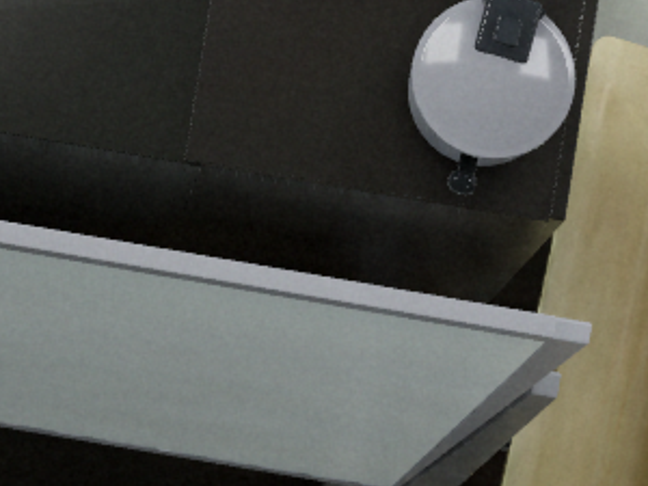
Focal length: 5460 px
Is the spot at pixel (476, 76) nearer the camera than the spot at pixel (621, 320), or is it the reverse?
spot at pixel (476, 76)
Compute the norm of the vector from the spot at pixel (577, 240) to the spot at pixel (376, 130). Give it in feet.
2.2
Depth of the spot at pixel (376, 130) from the viewer? Give it in feet.
14.3
what is distance of the spot at pixel (644, 316) to the camera
Give it in feet.
16.4
Along the viewing direction, how far away is the spot at pixel (577, 240)? Give it in feet.
16.4
What's the depth to the spot at pixel (521, 454)? Give it in feet.
16.3
Between the spot at pixel (521, 454) and the spot at pixel (476, 76), what's the distance? Give it in feet.
2.6
Depth reading at the spot at pixel (452, 212)? Give it in feet.
14.4
